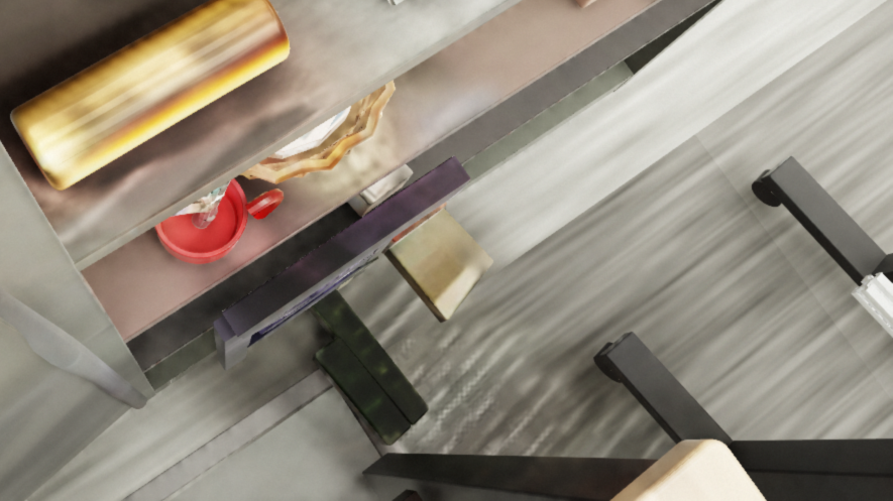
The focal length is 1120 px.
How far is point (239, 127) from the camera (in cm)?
51.3
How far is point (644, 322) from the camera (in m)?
1.733
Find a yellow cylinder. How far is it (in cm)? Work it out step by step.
Location: (152, 88)
Edges: (30, 154), (275, 10)
Size in pixels = √((275 − 30)² + (154 − 10)²) = 284 px
True size ≈ 11.9 cm
Depth = focal length × true size ÷ size in pixels = 1120 × 11.9 ÷ 284 = 46.9 cm
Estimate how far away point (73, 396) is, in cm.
87.1
